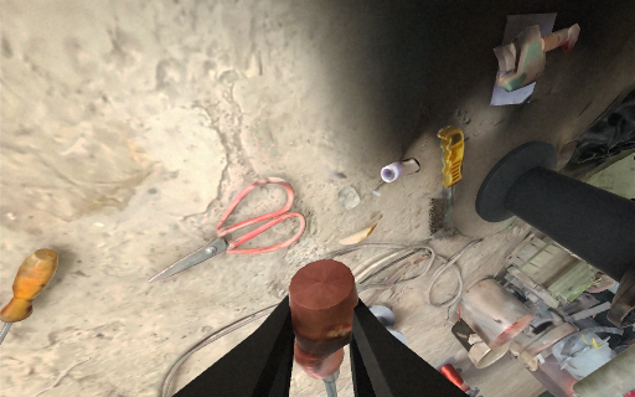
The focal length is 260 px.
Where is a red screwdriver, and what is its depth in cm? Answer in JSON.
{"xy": [319, 321], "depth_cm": 8.4}
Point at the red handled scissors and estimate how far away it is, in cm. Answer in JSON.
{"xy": [217, 241], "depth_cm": 30.0}
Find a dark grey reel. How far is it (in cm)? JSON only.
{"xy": [603, 215], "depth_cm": 32.6}
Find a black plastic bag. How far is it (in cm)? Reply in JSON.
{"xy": [609, 145], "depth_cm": 44.2}
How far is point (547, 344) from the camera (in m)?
0.553
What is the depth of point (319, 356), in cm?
11.0
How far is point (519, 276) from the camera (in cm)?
55.5
